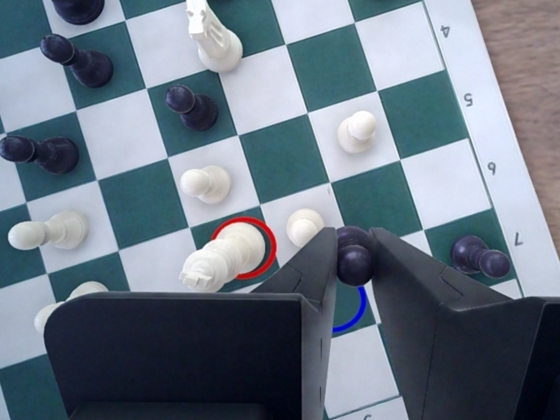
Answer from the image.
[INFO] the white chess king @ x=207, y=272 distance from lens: 12.0 centimeters
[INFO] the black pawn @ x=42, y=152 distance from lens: 17.2 centimeters
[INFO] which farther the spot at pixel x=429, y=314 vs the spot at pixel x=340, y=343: The spot at pixel x=340, y=343
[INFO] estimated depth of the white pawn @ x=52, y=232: 17.2 centimeters
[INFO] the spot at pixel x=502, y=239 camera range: 16.2 centimeters
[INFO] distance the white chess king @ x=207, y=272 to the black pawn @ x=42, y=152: 11.3 centimeters
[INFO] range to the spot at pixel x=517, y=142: 16.1 centimeters
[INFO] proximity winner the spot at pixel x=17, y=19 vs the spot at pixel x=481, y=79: The spot at pixel x=481, y=79
